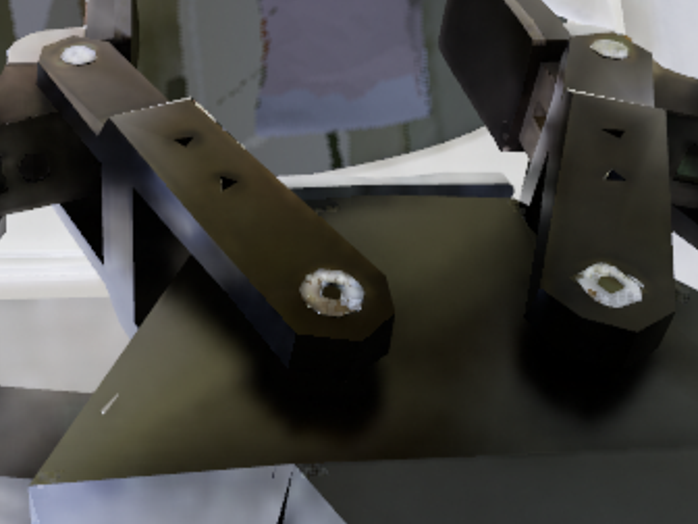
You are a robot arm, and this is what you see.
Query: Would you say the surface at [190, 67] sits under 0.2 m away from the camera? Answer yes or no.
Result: No
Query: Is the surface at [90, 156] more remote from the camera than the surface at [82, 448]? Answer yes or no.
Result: Yes
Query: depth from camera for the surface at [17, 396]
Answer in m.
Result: About 0.079 m
